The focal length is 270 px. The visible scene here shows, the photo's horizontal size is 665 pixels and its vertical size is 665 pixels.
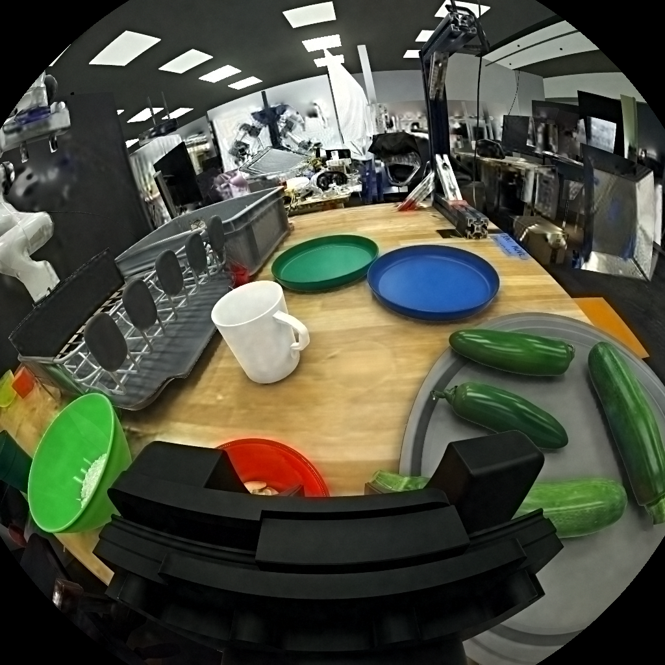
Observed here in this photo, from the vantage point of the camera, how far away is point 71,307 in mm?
348

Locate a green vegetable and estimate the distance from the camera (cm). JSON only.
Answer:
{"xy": [615, 389], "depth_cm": 13.6}

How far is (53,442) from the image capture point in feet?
0.550

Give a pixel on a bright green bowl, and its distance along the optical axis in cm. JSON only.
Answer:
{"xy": [70, 439], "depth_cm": 18.7}

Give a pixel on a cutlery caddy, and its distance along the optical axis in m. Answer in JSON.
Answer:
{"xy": [95, 286], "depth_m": 0.406}

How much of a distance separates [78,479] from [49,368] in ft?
0.458

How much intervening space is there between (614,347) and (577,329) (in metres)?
0.072

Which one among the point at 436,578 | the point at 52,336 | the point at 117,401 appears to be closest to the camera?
the point at 436,578

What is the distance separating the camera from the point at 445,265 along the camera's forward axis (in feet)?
1.271

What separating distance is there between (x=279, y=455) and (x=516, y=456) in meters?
0.155

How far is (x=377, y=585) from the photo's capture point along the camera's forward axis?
21 millimetres

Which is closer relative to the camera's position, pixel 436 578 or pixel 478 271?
pixel 436 578

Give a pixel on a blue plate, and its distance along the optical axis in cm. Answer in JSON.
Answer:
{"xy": [432, 289], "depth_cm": 34.4}

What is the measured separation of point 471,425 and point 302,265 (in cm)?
37.6

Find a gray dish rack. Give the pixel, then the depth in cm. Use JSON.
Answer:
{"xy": [115, 366], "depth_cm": 19.7}

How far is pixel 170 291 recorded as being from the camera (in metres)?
0.278

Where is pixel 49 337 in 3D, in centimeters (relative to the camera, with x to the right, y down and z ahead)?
(-52.0, 0.9, 29.4)

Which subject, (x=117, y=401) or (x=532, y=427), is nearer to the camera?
(x=532, y=427)

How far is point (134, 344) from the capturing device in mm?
336

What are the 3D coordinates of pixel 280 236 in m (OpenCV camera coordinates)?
(-0.127, -0.234, 0.616)

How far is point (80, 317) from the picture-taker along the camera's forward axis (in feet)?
1.210

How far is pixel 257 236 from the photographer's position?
1.650 ft

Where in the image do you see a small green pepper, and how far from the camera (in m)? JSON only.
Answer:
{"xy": [500, 414], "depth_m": 0.166}
